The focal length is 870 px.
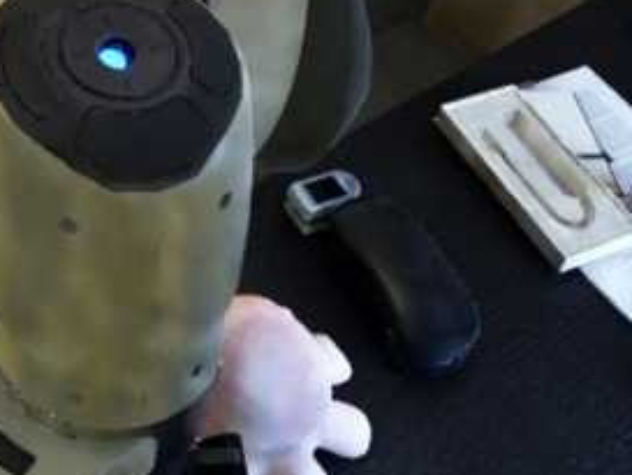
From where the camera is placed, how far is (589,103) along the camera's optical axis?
3.185 ft

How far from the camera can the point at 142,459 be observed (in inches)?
12.60

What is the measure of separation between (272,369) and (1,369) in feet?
0.849

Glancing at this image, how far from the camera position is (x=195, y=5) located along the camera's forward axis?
25.5 cm

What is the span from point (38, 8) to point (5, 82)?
0.025 meters

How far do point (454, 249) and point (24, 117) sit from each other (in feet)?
1.973

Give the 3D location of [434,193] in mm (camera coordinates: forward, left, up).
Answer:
(831, -109, 39)

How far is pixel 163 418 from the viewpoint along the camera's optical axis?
1.015ft

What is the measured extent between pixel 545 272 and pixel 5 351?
0.585 meters

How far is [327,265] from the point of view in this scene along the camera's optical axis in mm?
744

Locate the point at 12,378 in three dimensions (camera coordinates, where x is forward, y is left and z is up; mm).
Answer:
(302, 108, -50)

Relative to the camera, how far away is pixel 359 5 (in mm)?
347

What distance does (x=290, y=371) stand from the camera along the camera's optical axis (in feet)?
1.819

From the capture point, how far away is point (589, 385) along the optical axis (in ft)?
2.359
